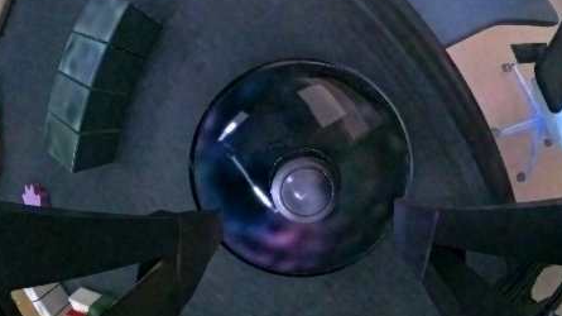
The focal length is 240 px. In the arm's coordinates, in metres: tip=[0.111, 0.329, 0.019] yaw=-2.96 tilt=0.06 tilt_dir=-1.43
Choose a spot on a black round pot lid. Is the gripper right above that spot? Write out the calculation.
Black round pot lid: pixel (340, 177)
Spot straight below the gripper: (303, 213)
Offset right in the picture ≈ 0.016 m
Offset up in the picture ≈ 0.011 m
Picture right, in the arm's axes = (cos(yaw), sin(yaw)) = (cos(-2.96), sin(-2.96)) = (-0.984, -0.181)
Picture up, in the arm's axes = (-sin(yaw), cos(yaw)) = (0.181, -0.984)
Move = offset right × picture right + offset up × picture up = 0.016 × (-0.984, -0.181) + 0.011 × (0.181, -0.984) = (-0.014, -0.014) m
Target = tip + move = (0.111, 0.329) + (-0.014, -0.014) = (0.097, 0.315) m
Length of the move = √((-0.014)² + (-0.014)²) = 0.01980 m
Lined up (within 0.02 m)? 0.01980 < 0.02, so yes
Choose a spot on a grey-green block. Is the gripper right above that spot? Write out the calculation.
Grey-green block: pixel (113, 13)
Spot straight below the gripper: (303, 213)
Offset right in the picture ≈ -0.089 m
Offset up in the picture ≈ 0.092 m
Picture right, in the arm's axes = (cos(yaw), sin(yaw)) = (cos(-2.96), sin(-2.96)) = (-0.984, -0.181)
Picture up, in the arm's axes = (-sin(yaw), cos(yaw)) = (0.181, -0.984)
Move = offset right × picture right + offset up × picture up = -0.089 × (-0.984, -0.181) + 0.092 × (0.181, -0.984) = (0.104, -0.074) m
Target = tip + move = (0.111, 0.329) + (0.104, -0.074) = (0.215, 0.255) m
Length of the move = √(0.104² + (-0.074)²) = 0.128 m
Lined up (within 0.02 m)? 0.128 ≥ 0.02, so no
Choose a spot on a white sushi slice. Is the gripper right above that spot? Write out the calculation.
White sushi slice: pixel (58, 290)
Spot straight below the gripper: (303, 213)
Offset right in the picture ≈ -0.251 m
Offset up in the picture ≈ -0.119 m
Picture right, in the arm's axes = (cos(yaw), sin(yaw)) = (cos(-2.96), sin(-2.96)) = (-0.984, -0.181)
Picture up, in the arm's axes = (-sin(yaw), cos(yaw)) = (0.181, -0.984)
Move = offset right × picture right + offset up × picture up = -0.251 × (-0.984, -0.181) + (-0.119) × (0.181, -0.984) = (0.225, 0.163) m
Target = tip + move = (0.111, 0.329) + (0.225, 0.163) = (0.336, 0.492) m
Length of the move = √(0.225² + 0.163²) = 0.278 m
Lined up (within 0.02 m)? 0.278 ≥ 0.02, so no
